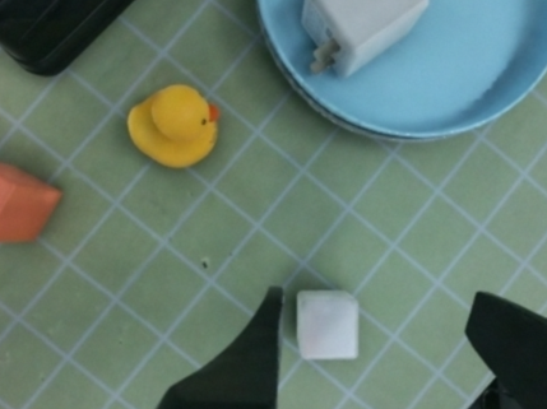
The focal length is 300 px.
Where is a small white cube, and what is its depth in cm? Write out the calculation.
Location: (332, 316)
Endpoints: (327, 290), (327, 359)
Apparent span = 359 - 290 = 69 px
Actual span ≈ 3.9 cm
Depth = focal length · actual span / apparent span = 300 · 3.9 / 69 = 17.0 cm
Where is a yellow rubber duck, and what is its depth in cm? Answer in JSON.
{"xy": [174, 111], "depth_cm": 14.9}
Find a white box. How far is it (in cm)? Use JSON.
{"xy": [367, 21], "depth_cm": 15.3}
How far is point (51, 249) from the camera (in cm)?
18.8
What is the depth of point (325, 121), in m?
0.195
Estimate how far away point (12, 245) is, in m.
0.187
